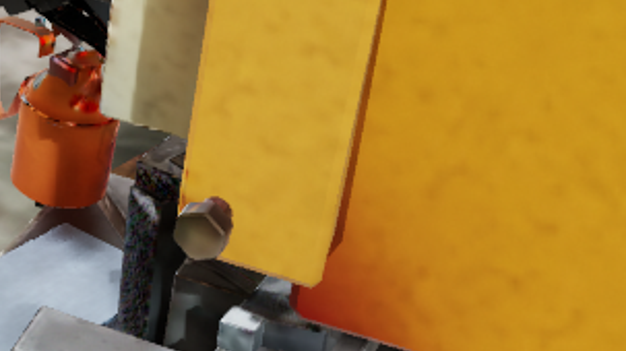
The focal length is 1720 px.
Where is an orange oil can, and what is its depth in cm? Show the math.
Location: (73, 166)
Edge pixels: (30, 20), (74, 208)
Apparent span = √((74 - 30)² + (208 - 20)²) = 193 px
Real span ≈ 13.0 cm
Distance from the camera = focal length × real span / apparent span = 1720 × 13.0 / 193 = 115.9 cm
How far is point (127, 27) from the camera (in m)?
0.791
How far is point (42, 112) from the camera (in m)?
1.155
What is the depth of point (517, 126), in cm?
61.0
